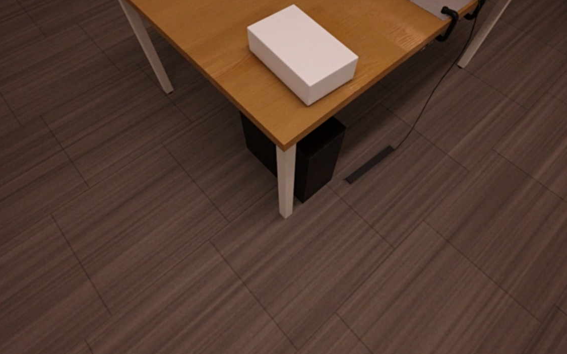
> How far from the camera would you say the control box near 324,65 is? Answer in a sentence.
It's about 0.74 m away.
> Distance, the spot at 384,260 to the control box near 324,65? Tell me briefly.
0.94 m or so.
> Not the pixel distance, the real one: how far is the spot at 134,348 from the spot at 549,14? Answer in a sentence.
I get 3.17 m.
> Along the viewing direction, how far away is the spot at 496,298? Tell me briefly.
1.25 m.
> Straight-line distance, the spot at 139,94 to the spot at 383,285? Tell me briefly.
Around 1.66 m, point to point.
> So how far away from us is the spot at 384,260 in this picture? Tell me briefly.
Depth: 1.33 m.
